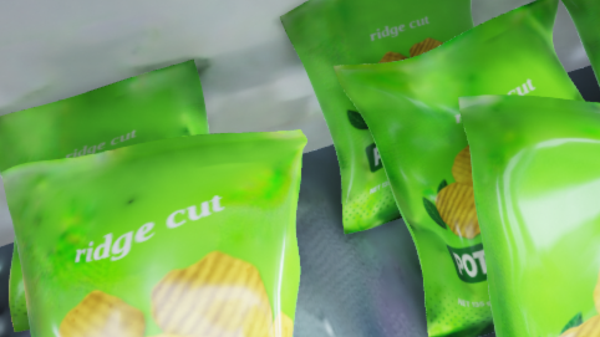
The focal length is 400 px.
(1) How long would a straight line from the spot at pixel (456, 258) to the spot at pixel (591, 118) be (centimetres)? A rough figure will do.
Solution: 13cm
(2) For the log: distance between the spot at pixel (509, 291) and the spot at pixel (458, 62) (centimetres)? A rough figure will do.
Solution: About 17cm apart.
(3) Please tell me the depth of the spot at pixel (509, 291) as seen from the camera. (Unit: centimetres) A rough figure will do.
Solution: 23cm or so.
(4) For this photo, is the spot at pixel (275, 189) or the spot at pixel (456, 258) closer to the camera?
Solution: The spot at pixel (275, 189) is the nearer one.
